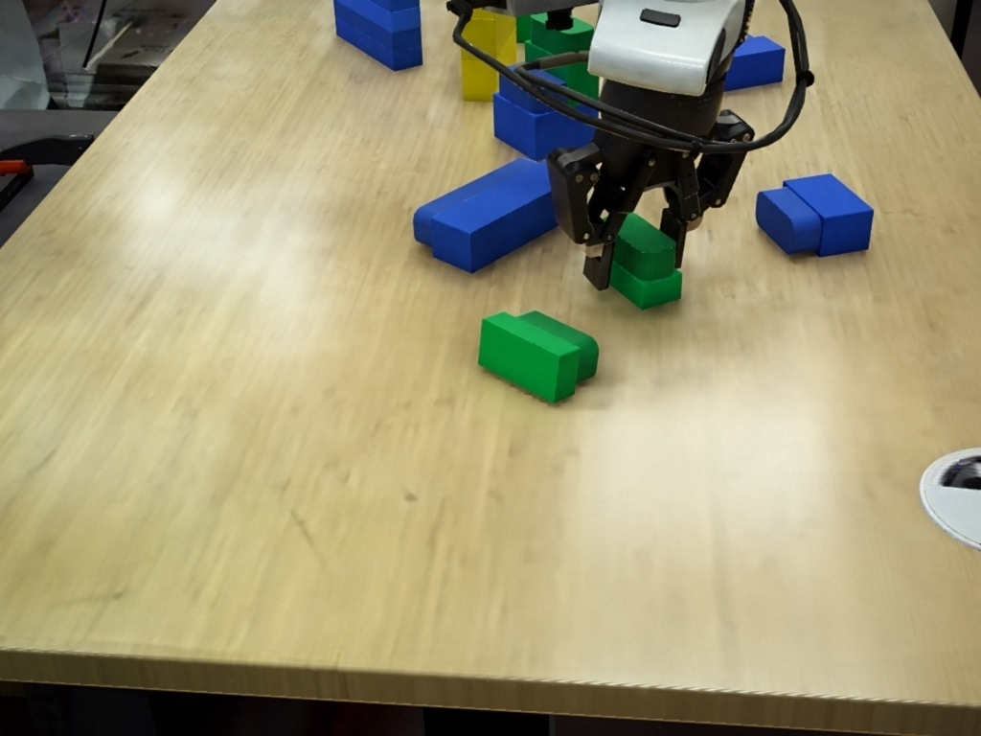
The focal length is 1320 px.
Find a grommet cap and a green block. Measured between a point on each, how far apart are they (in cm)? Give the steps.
Grommet cap: pixel (958, 517), depth ≈ 68.0 cm
Green block: pixel (529, 348), depth ≈ 77.6 cm
Gap in the image plane ≈ 23.6 cm
Depth gap = 77.6 - 68.0 = 9.6 cm
Distance = √(gap in the image plane² + depth gap²) = √(23.6² + 9.6²) = 25.5 cm
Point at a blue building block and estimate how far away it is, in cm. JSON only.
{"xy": [379, 53], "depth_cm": 126.0}
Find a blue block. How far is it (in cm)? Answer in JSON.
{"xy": [484, 211], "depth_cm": 92.3}
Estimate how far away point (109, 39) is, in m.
2.036
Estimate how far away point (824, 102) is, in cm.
115.5
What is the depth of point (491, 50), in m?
1.147
